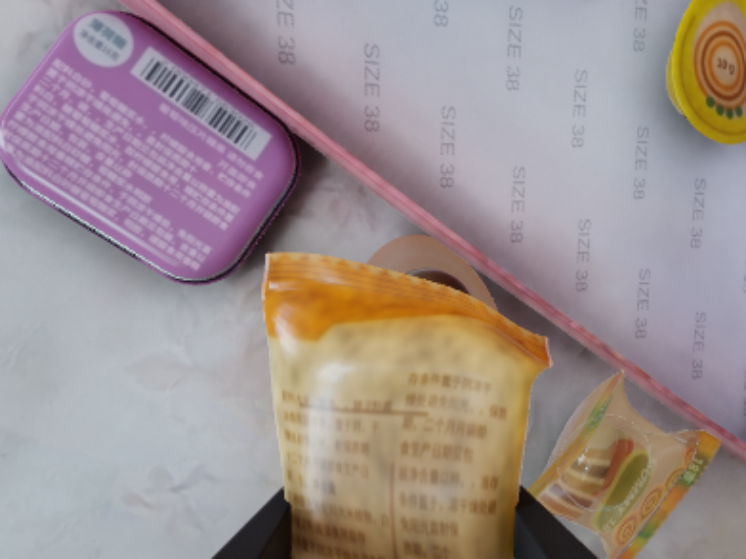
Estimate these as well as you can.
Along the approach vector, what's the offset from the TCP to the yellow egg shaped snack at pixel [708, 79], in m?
0.083 m.
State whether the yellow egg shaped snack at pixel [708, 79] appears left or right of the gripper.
Right.
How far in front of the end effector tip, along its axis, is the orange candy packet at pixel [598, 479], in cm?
3.2 cm.
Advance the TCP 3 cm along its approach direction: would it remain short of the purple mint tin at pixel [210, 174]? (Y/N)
Y.
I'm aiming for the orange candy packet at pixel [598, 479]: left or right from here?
Right.
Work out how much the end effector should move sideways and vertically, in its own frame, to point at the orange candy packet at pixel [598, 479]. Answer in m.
Right by 0.056 m, down by 0.026 m.
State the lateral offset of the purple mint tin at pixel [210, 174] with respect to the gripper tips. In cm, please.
Left by 4.4 cm.
